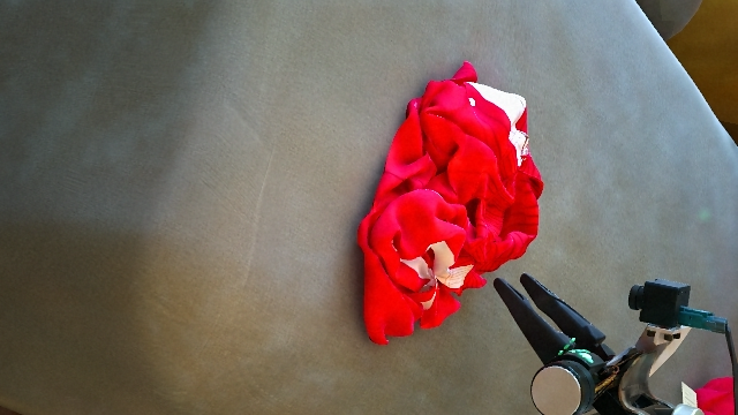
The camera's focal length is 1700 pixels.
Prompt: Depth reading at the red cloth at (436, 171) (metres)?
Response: I'd say 1.24 m.

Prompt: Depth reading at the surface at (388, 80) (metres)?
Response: I'd say 1.22 m.

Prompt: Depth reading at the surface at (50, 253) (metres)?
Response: I'd say 1.13 m.

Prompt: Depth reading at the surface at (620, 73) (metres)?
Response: I'd say 1.57 m.

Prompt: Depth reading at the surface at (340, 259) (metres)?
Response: I'd say 1.19 m.

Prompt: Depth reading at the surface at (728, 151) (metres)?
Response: I'd say 1.93 m.

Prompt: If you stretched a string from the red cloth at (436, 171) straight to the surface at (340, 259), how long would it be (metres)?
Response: Estimated: 0.11 m.

